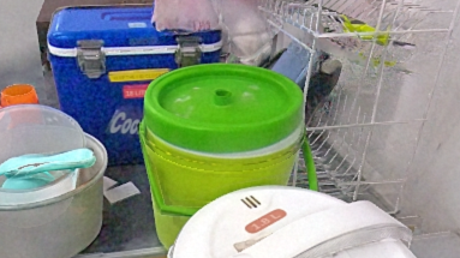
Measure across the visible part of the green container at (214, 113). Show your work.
Actual size: about 21.2 cm
Opposite edges: (143, 113), (304, 113)
Apparent size = 304 - 143 = 161 px
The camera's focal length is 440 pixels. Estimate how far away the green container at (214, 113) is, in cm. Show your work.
Depth = focal length * actual size / apparent size = 440 * 21.2 / 161 = 57.9 cm
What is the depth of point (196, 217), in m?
0.481
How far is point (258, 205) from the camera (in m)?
0.483
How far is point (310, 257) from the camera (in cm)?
40.4
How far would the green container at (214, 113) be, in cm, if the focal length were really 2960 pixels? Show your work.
Depth = focal length * actual size / apparent size = 2960 * 21.2 / 161 = 389.8 cm
